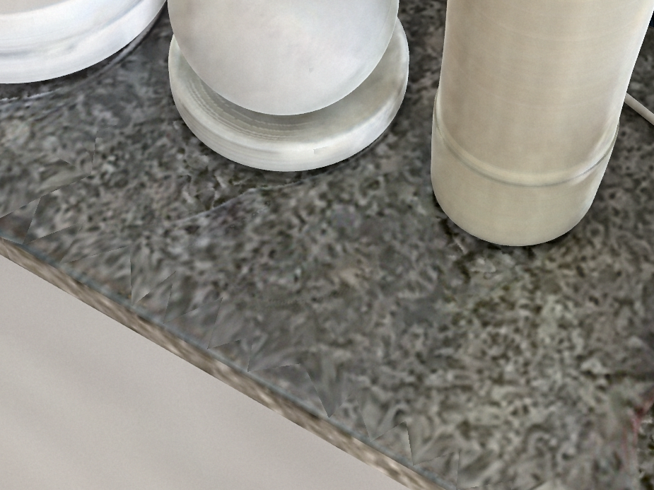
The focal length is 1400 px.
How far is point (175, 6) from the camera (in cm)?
58.3
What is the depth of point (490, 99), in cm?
52.2
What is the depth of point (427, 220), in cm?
61.5
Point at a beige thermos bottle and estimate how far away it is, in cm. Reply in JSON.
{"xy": [549, 137], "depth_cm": 53.1}
